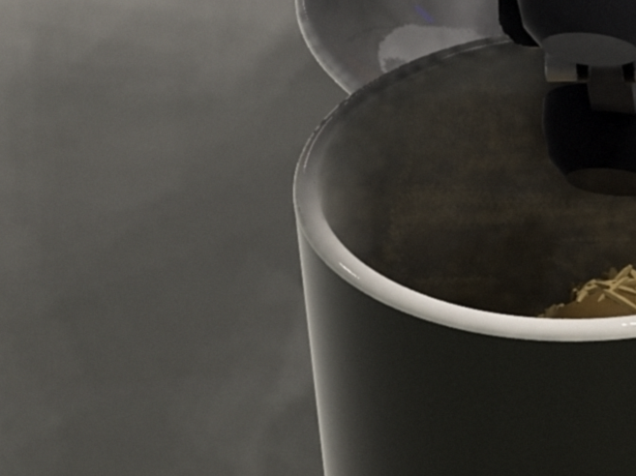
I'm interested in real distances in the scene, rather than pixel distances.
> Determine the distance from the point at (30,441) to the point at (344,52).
99mm
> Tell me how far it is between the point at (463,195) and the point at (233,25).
207mm
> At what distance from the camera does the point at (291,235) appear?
769mm
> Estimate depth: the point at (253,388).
726mm
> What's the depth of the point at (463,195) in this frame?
641mm
